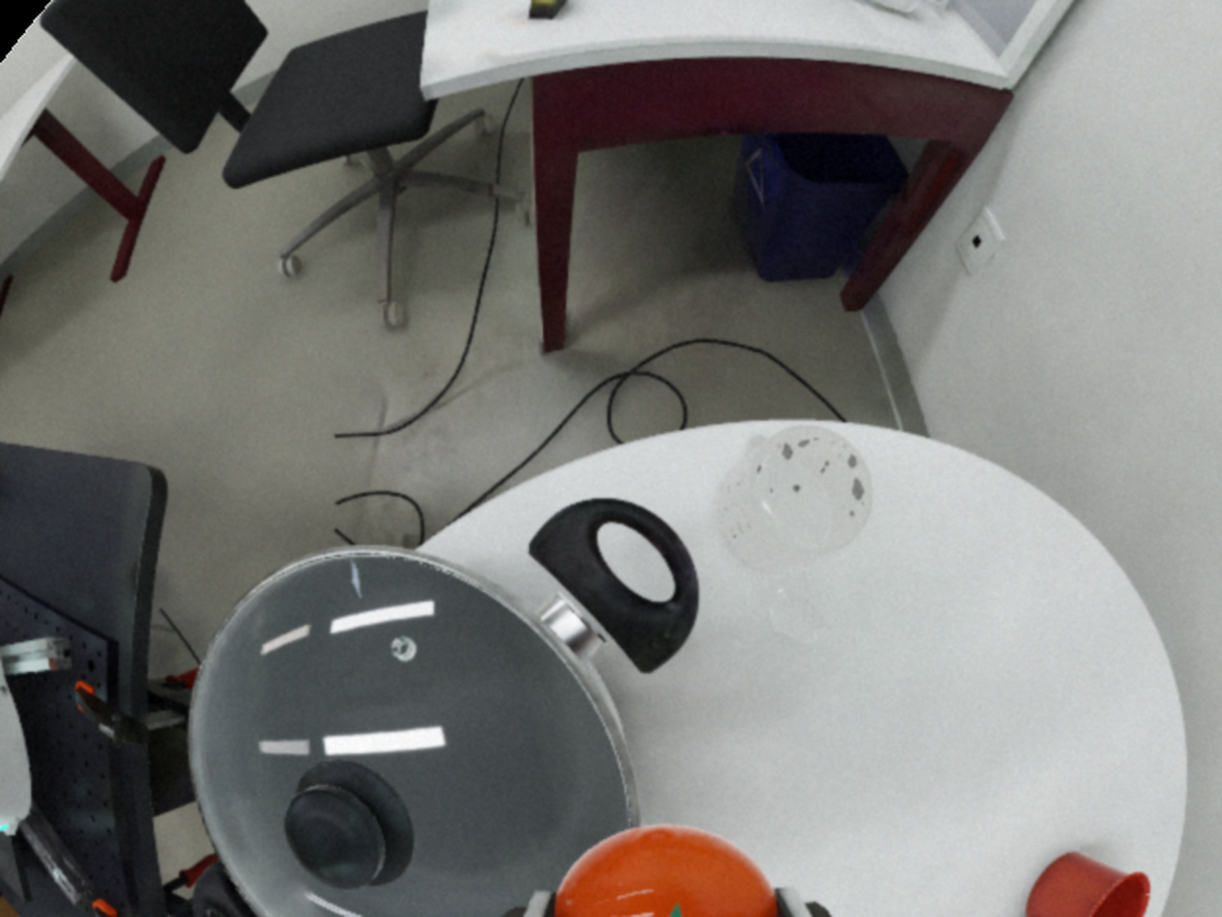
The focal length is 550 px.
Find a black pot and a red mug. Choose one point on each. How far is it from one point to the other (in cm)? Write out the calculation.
Black pot: at (592, 579), depth ≈ 23.2 cm
Red mug: at (1073, 896), depth ≈ 26.1 cm
Offset in the image plane ≈ 44.0 cm
Depth offset = 26.1 - 23.2 = 2.9 cm
Distance = √(offset in the image plane² + depth offset²) = √(44.0² + 2.9²) = 44.1 cm
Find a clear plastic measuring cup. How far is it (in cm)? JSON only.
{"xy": [808, 489], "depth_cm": 26.3}
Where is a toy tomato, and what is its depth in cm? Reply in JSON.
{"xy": [687, 912], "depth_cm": 10.4}
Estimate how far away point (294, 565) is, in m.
0.225
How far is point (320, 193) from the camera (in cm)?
122.5
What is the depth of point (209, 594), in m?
1.058
